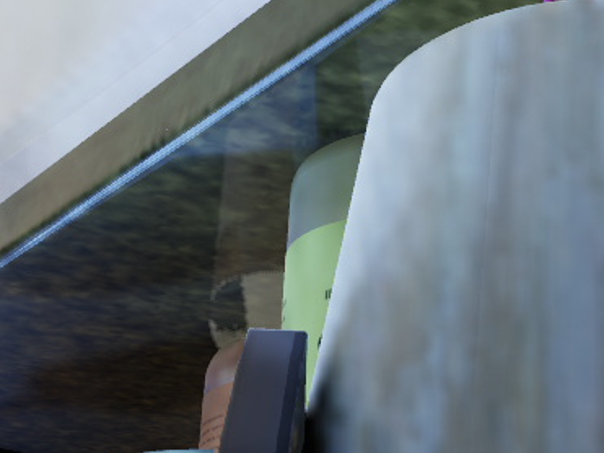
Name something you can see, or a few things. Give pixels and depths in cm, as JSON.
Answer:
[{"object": "small potted plant", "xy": [542, 225], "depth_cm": 14.2}]

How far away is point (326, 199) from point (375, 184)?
0.471 ft

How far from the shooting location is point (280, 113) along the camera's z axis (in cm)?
30.7

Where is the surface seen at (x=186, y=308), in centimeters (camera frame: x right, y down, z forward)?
(-3.7, 2.6, 43.3)

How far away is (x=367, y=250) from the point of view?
0.16m

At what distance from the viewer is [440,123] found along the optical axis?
15.8 cm

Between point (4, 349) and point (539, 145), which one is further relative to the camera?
point (4, 349)

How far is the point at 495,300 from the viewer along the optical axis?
0.14m

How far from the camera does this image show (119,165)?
0.35m

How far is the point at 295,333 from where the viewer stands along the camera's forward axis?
0.16m

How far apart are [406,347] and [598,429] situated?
24 millimetres

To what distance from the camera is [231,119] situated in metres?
0.31

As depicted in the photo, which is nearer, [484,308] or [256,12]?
[484,308]

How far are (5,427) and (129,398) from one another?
0.08m

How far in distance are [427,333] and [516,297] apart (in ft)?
0.04

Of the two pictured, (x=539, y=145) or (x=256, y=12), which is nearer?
(x=539, y=145)

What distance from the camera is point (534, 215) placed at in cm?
14.3

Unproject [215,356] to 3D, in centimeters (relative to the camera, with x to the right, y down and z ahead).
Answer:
(-2.9, 4.4, 45.6)
